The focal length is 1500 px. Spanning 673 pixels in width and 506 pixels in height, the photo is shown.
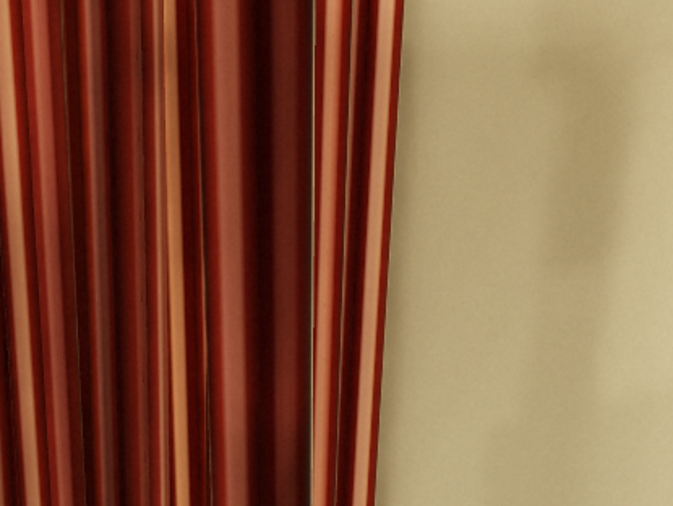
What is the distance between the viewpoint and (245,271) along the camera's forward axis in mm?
79

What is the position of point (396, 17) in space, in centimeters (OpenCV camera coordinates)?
(0.5, -1.9, 12.0)

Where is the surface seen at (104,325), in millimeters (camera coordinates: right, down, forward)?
(-20, 6, 127)

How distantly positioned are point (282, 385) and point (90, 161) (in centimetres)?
4.5

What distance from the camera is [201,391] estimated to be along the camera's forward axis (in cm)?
13.3

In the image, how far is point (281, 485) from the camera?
8.6 cm

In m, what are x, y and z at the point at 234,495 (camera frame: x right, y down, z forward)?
(-0.006, 0.014, 0.086)

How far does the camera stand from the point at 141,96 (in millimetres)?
119

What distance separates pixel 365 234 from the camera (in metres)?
0.127

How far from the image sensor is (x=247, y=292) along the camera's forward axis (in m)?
0.080

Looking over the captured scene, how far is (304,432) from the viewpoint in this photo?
8.4 centimetres

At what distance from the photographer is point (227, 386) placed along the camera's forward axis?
8.2 centimetres

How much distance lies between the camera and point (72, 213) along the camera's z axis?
0.402 feet
